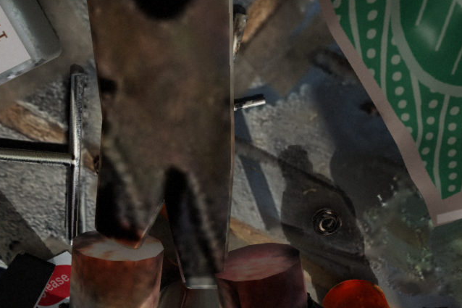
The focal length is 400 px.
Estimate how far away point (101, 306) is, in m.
0.079
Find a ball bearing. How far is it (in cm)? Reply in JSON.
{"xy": [334, 226], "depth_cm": 42.3}
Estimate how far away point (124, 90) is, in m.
0.076
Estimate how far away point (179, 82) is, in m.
0.075
